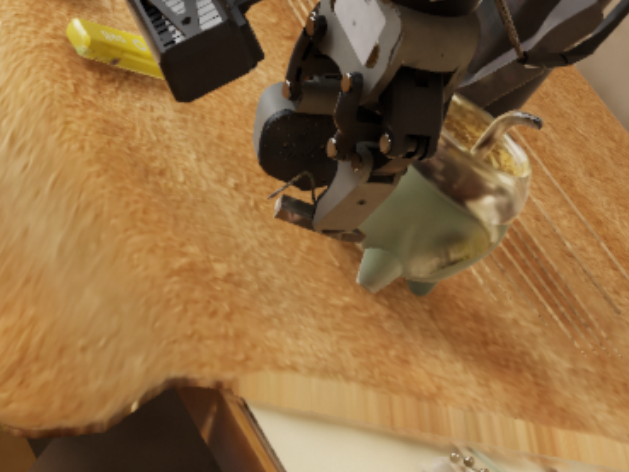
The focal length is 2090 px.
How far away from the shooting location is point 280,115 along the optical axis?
90.0 cm

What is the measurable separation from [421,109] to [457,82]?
0.83 inches

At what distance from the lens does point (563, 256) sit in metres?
1.20

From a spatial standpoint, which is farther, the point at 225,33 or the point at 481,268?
the point at 481,268

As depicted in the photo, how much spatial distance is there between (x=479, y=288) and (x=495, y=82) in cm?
12.4

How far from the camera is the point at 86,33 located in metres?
0.99

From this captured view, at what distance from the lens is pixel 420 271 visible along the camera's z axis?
989 millimetres

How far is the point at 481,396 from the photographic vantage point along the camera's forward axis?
971mm

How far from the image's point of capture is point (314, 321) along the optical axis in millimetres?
926

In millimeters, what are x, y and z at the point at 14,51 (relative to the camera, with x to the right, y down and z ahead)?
(-140, -86, 972)

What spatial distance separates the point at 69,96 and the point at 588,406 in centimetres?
30.3

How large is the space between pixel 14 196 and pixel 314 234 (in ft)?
0.50

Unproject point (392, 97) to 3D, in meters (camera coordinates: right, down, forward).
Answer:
(0.031, -0.055, 0.841)

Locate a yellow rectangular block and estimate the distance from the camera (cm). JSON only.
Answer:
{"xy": [111, 53], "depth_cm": 99.8}

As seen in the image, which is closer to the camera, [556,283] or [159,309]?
[159,309]

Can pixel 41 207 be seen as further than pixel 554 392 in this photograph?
No

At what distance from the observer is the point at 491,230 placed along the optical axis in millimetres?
982

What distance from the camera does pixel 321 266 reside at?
3.218ft
